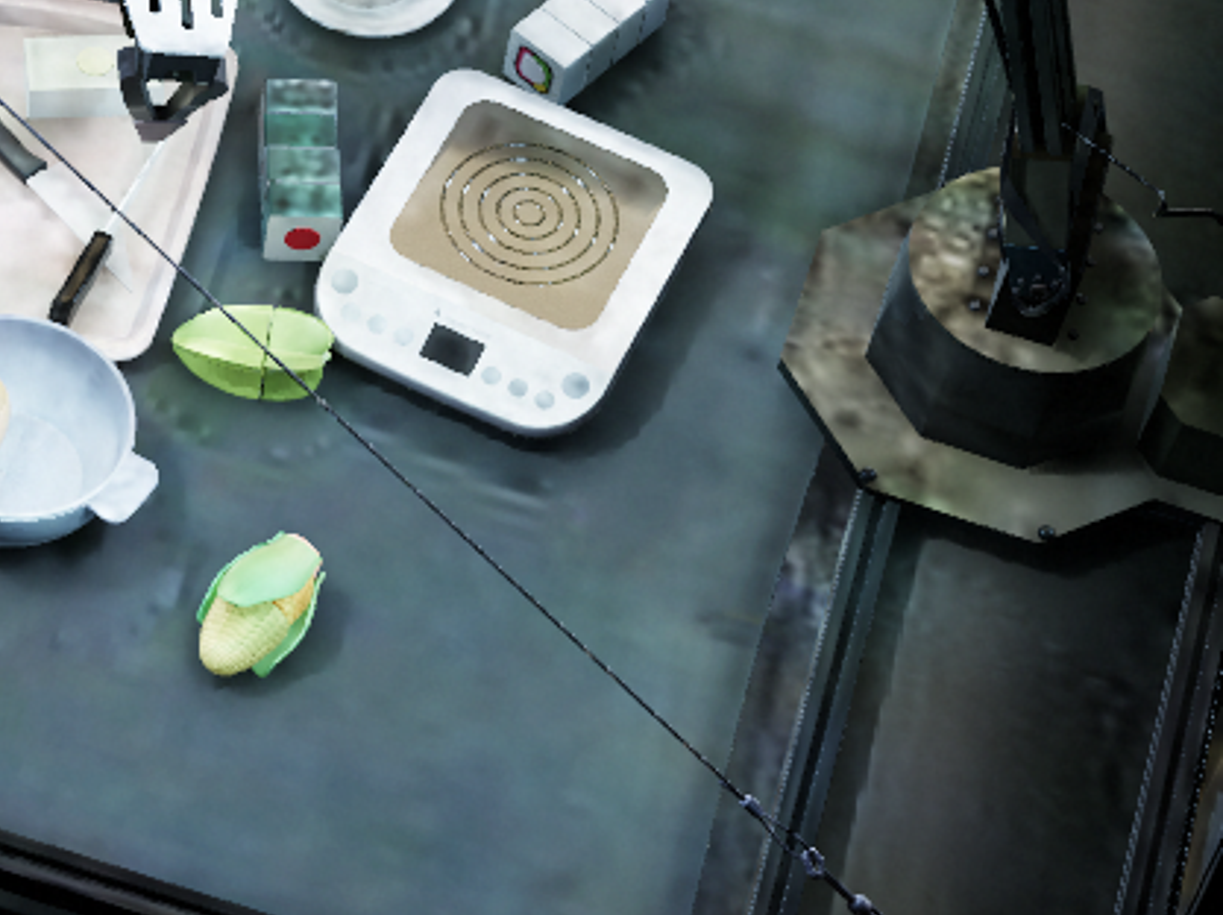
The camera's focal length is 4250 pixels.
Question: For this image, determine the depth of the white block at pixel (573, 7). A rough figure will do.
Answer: about 2.2 meters

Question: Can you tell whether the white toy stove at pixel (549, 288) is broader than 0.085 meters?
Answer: yes

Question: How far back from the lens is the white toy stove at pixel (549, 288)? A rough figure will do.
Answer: about 2.1 meters

